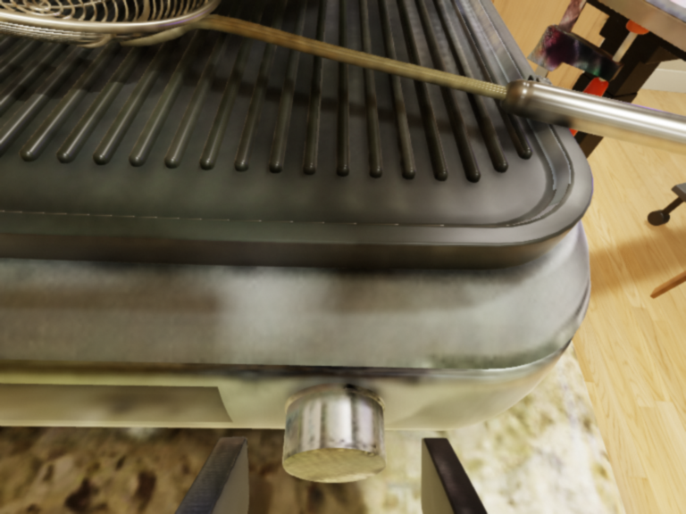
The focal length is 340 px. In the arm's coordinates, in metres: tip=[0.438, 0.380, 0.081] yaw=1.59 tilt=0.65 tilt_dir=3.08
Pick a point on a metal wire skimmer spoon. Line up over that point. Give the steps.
Metal wire skimmer spoon: at (666, 135)
Spot straight below the gripper: (333, 469)
Error right in the image ≈ 0.107 m
Error up in the image ≈ 0.093 m
Image right, in the arm's axes = (cos(yaw), sin(yaw)) = (cos(1.59), sin(1.59)) = (-0.019, 1.000)
Image up, in the arm's axes = (-sin(yaw), cos(yaw)) = (-1.000, -0.019)
Move = error right × image right + error up × image up = 0.107 × (-0.019, 1.000) + 0.093 × (-1.000, -0.019) = (-0.095, 0.105) m
Target = tip + move = (0.438, 0.380) + (-0.095, 0.105) = (0.343, 0.485) m
Distance to move = √((-0.095)² + 0.105²) = 0.142 m
Lined up before the move (within 0.02 m)? 0.142 ≥ 0.02, so no
